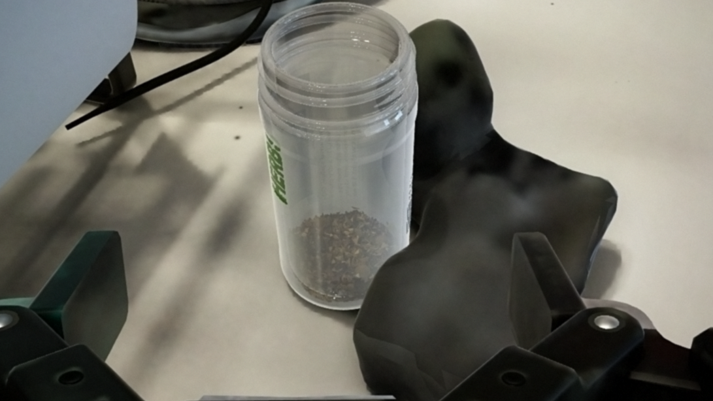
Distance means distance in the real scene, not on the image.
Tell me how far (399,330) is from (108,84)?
20.1 cm

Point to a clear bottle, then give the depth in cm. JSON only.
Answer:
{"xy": [339, 169], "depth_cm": 23.2}

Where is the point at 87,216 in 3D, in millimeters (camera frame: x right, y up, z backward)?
(-108, -6, -320)

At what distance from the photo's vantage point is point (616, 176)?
1.086 feet

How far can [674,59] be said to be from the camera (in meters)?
0.385

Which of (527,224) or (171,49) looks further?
(171,49)

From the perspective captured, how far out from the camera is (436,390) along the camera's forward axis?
24.1cm

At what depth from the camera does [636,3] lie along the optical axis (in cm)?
41.9

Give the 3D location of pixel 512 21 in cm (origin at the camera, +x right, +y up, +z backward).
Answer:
(7.9, 9.2, -41.0)

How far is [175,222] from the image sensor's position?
1.040 feet

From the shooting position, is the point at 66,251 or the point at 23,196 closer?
the point at 66,251

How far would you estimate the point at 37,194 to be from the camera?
0.329 metres

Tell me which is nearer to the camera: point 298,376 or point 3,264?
point 298,376

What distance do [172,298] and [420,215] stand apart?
9.5 cm

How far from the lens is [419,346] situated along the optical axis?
243 millimetres

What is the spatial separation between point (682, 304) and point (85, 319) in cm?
21.5

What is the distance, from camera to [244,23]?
391mm

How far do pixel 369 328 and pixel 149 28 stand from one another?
0.710 ft
